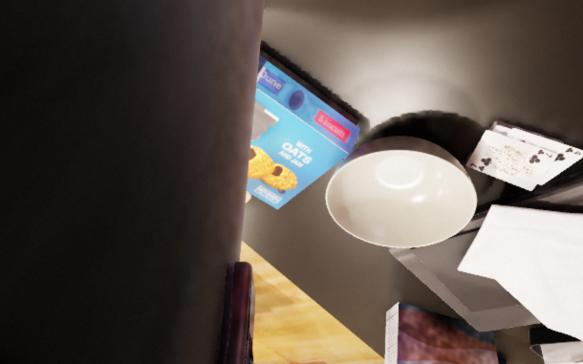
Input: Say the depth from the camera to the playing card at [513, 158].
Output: 17.9 in
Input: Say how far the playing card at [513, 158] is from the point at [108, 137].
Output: 18.7 in
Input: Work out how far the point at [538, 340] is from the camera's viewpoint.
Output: 27.6 in
